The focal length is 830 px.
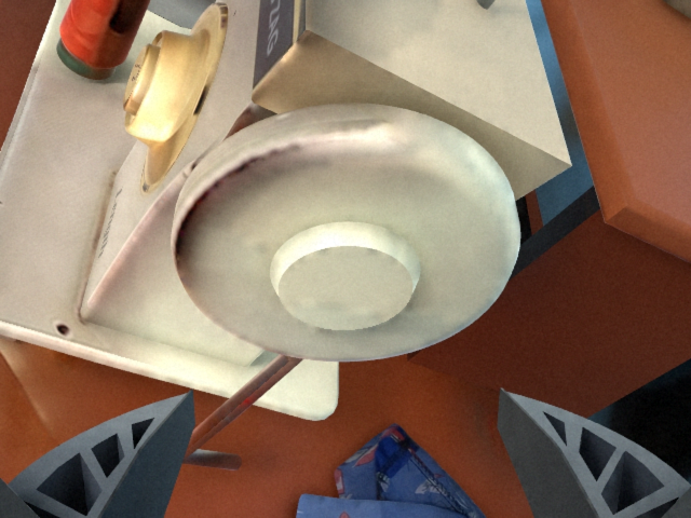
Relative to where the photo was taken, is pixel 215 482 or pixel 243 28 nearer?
pixel 243 28

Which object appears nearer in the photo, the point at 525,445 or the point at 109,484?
the point at 109,484

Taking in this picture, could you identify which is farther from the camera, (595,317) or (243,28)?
(595,317)

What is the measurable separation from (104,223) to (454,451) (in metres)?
0.257

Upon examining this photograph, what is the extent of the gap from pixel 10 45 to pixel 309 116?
0.360m

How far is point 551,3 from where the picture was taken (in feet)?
1.677

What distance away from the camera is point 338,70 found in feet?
0.678

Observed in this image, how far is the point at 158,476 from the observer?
0.182 meters

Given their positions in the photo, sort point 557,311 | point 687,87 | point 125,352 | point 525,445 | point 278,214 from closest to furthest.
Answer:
point 525,445 → point 278,214 → point 125,352 → point 557,311 → point 687,87

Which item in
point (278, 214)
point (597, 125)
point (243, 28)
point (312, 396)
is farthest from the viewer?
point (597, 125)

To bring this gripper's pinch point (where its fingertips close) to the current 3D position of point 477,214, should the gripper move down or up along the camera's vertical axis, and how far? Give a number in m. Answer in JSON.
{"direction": "up", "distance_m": 0.044}

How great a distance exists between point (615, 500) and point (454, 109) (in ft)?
0.337

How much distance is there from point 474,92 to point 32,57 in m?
0.366

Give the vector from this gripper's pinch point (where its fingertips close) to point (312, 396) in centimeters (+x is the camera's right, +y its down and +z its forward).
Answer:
(-1.6, 3.4, 18.8)

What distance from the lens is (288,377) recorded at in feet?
1.302

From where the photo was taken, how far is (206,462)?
1.214ft

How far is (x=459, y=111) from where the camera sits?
21.6cm

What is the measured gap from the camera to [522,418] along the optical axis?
0.194 metres

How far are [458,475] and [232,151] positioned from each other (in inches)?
13.55

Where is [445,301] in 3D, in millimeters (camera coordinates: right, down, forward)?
(30, 13, 251)

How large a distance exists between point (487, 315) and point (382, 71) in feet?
1.009

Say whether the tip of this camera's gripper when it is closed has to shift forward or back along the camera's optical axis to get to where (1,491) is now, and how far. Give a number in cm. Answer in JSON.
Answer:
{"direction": "back", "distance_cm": 6.5}

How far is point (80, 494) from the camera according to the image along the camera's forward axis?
173 millimetres

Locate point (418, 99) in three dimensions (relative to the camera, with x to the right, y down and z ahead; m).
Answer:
(0.019, -0.041, 0.213)

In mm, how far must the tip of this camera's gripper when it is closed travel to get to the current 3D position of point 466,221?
55

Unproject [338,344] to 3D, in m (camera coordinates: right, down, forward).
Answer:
(-0.002, 0.028, 0.269)

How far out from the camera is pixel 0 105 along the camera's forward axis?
468 millimetres
